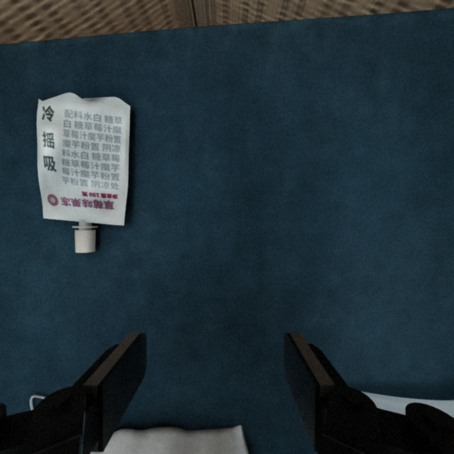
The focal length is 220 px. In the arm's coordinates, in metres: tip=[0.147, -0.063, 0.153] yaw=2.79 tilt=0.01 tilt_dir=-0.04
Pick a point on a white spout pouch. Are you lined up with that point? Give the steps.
White spout pouch: at (79, 127)
Going straight down, the gripper lands at: (221, 288)
Gap right in the picture ≈ -0.120 m
Gap up in the picture ≈ 0.146 m
Picture right, in the arm's axes = (cos(yaw), sin(yaw)) = (cos(2.79), sin(2.79)) = (-0.939, 0.344)
Picture up, in the arm's axes = (-sin(yaw), cos(yaw)) = (-0.344, -0.939)
Move = gap right * picture right + gap up * picture up = -0.120 * (-0.939, 0.344) + 0.146 * (-0.344, -0.939) = (0.062, -0.178) m
New position = tip + move = (0.147, -0.063) + (0.062, -0.178) = (0.209, -0.241) m
Distance to move = sqrt(0.062^2 + (-0.178)^2) = 0.188 m
Lined up (within 0.02 m)? 0.188 >= 0.02, so no
